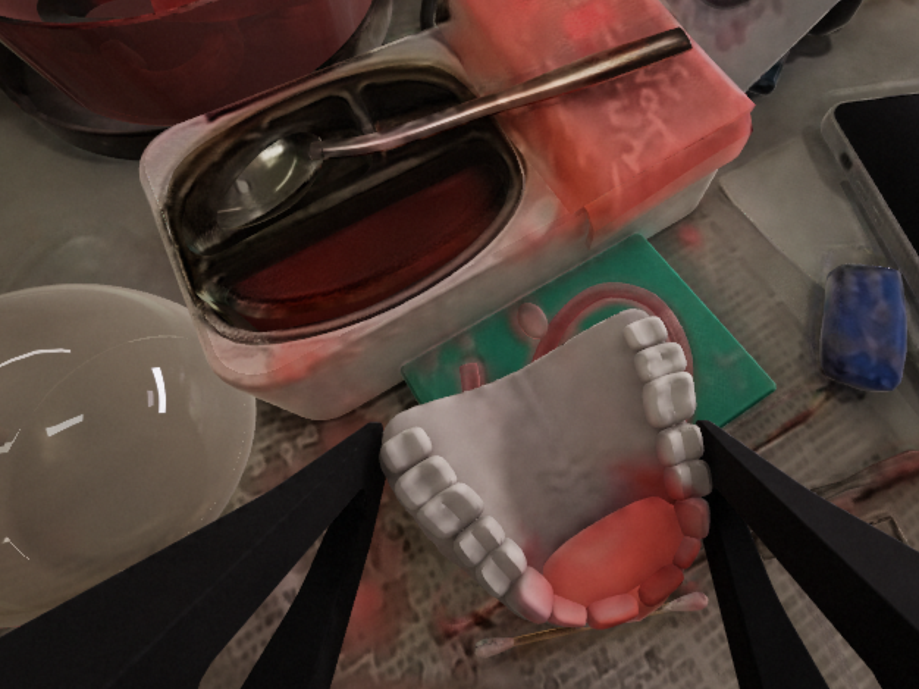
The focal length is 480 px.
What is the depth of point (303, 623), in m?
0.088
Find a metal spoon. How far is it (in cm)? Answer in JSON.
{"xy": [282, 190], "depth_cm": 16.9}
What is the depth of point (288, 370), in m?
0.133
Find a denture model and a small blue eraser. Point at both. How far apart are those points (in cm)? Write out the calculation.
Denture model: pixel (573, 539), depth ~ 9.9 cm
Small blue eraser: pixel (852, 296), depth ~ 18.1 cm
Difference across the image ~ 12.4 cm
Depth difference = 18.1 - 9.9 = 8.2 cm
Straight-line distance = sqrt(difference across the image**2 + depth difference**2) = sqrt(12.4**2 + 8.2**2) = 14.9 cm
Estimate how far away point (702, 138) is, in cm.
16.1
